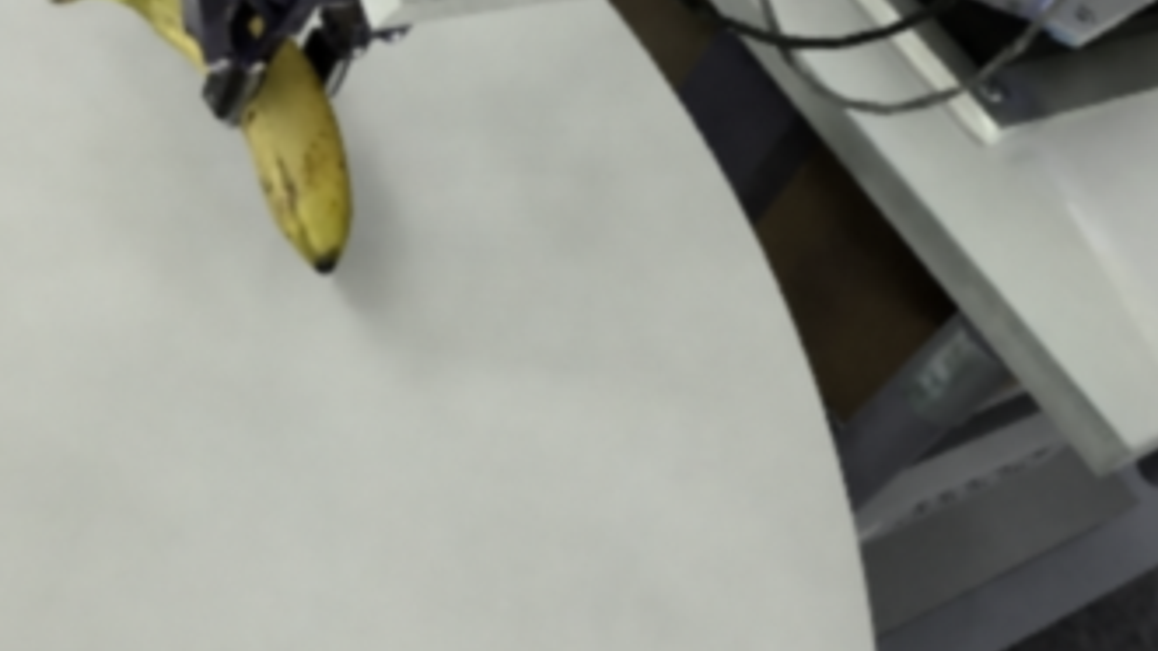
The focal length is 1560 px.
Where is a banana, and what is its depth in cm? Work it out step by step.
Location: (281, 127)
Edge pixels: (255, 174), (342, 146)
Apparent size = √((342 − 255)² + (174 − 146)²) = 91 px
Real size ≈ 3.9 cm
Distance = focal length × real size / apparent size = 1560 × 3.9 / 91 = 66.9 cm
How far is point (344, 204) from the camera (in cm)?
63.7
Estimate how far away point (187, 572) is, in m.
0.57
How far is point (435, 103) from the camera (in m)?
0.79
